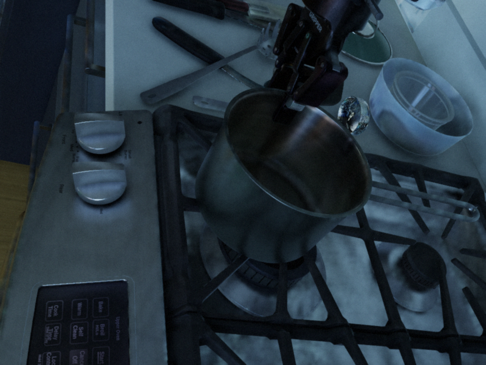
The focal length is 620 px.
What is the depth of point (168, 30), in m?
0.898
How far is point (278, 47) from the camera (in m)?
0.692
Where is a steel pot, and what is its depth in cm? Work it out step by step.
Location: (294, 181)
Edge pixels: (289, 261), (361, 148)
Size in pixels = √((361 − 289)² + (261 − 148)²) = 134 px
Real size ≈ 14.6 cm
Depth = focal length × real size ÷ size in pixels = 620 × 14.6 ÷ 134 = 67.6 cm
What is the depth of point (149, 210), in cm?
64.6
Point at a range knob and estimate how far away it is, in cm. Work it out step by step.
Location: (102, 183)
Edge pixels: (74, 183), (126, 183)
Size in pixels = 126 − 74 = 52 px
Real size ≈ 5.3 cm
Depth = focal length × real size ÷ size in pixels = 620 × 5.3 ÷ 52 = 63.2 cm
